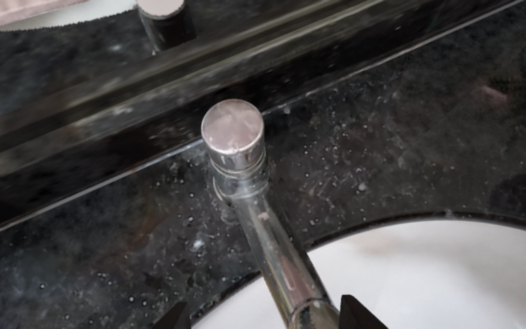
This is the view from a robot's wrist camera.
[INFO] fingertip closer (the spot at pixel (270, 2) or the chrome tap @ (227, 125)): the chrome tap @ (227, 125)
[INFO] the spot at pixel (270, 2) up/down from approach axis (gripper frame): 3 in up
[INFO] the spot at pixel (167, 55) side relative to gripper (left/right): left
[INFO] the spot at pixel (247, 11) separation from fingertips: 6 in
